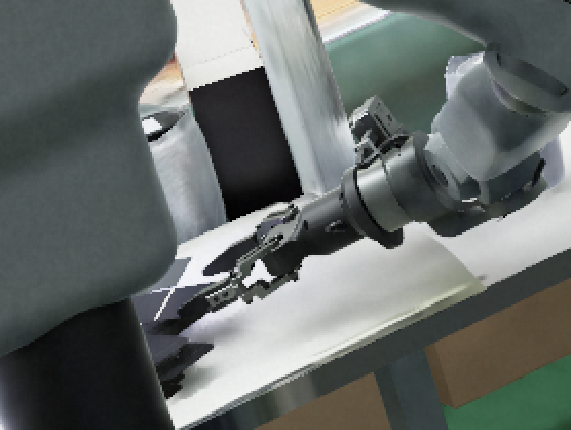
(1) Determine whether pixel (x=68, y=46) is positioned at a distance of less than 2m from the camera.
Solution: no
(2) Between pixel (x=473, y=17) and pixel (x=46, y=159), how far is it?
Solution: 0.34m
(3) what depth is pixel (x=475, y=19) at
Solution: 3.26m
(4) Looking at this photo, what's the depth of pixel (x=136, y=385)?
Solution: 3.34m
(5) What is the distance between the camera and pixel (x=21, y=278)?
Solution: 3.26m
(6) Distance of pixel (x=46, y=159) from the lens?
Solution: 3.25m
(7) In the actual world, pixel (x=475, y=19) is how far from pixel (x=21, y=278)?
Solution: 0.40m
